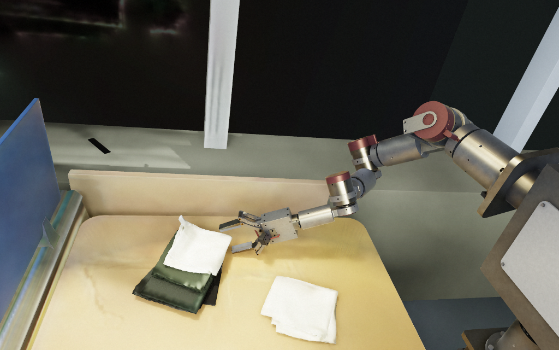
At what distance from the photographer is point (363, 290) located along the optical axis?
42.62 inches

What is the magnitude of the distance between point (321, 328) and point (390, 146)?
1.764ft

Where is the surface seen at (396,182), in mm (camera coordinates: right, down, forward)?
(496, 31, 1625)

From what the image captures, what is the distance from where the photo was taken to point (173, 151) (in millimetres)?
1560

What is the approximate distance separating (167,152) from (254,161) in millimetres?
351

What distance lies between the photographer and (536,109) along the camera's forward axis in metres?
1.789

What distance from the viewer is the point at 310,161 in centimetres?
165.9

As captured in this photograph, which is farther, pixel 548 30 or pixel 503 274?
pixel 548 30

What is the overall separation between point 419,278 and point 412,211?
0.478m

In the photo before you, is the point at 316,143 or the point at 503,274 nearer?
the point at 503,274

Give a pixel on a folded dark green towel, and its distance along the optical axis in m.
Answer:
(156, 290), 0.929 m

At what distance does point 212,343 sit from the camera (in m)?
0.880

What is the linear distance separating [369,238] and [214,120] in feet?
2.500

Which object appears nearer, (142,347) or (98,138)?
(142,347)

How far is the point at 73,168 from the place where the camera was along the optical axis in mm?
1367

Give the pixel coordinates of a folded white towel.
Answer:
(210,250)

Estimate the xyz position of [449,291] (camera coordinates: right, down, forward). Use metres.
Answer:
(0.910, 0.626, 2.052)

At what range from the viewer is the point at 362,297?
1059 mm

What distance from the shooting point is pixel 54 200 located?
102.2cm
